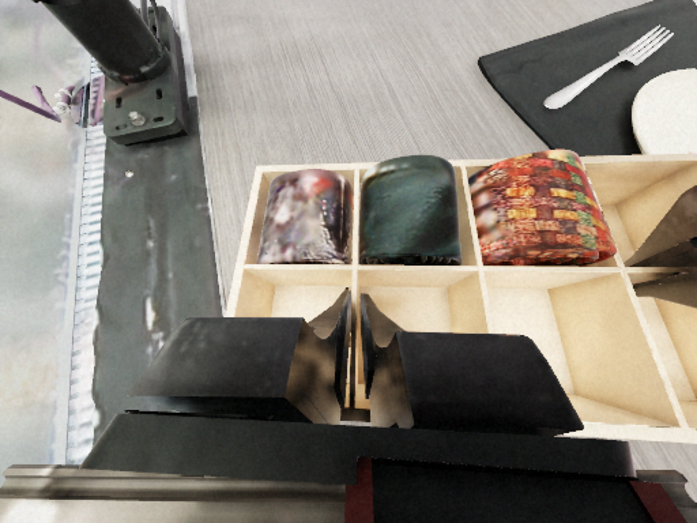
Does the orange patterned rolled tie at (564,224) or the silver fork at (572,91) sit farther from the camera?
silver fork
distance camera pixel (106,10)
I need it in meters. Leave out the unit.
0.184
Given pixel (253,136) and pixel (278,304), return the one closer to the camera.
pixel (278,304)
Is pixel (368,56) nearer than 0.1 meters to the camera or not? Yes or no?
No.
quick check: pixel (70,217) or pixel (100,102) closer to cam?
pixel (70,217)
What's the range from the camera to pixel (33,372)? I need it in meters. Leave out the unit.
0.170
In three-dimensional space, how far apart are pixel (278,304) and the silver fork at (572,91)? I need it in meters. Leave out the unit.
0.410
